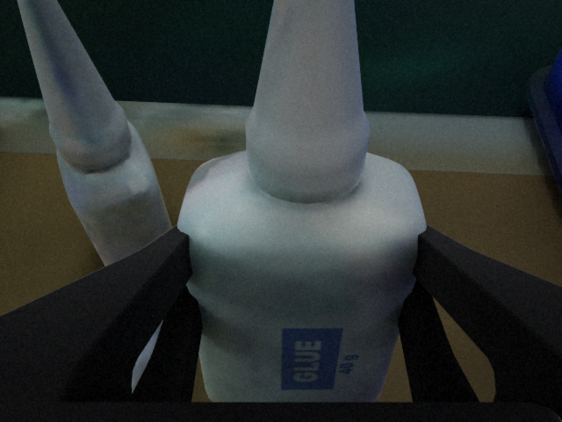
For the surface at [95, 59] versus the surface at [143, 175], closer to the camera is the surface at [143, 175].
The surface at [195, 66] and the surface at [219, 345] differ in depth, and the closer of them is the surface at [219, 345].
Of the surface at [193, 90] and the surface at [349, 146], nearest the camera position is the surface at [349, 146].
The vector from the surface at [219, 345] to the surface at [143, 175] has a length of 8 cm.
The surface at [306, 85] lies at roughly 9 cm from the camera.
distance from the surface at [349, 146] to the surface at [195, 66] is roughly 26 cm
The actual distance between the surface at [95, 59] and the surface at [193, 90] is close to 7 cm.
